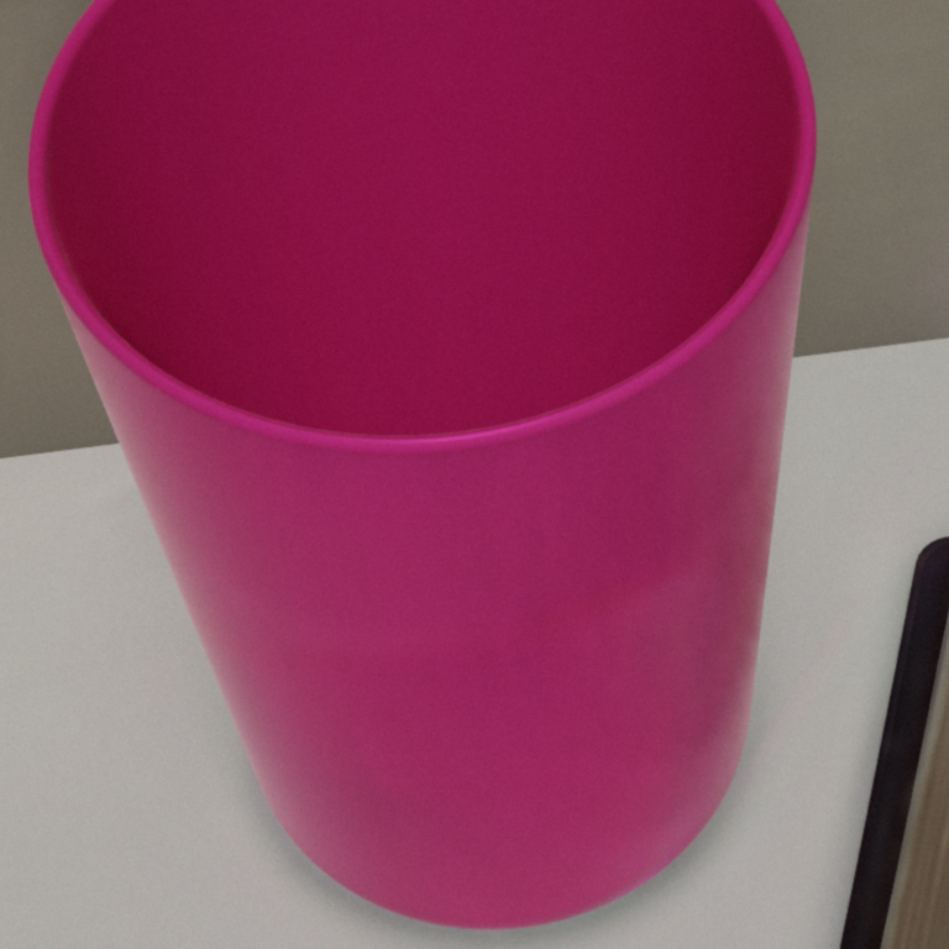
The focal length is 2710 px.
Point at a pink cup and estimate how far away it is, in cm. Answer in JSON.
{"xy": [518, 454], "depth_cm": 27.4}
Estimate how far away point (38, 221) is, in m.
0.288
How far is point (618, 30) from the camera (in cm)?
33.1
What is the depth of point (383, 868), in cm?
36.7
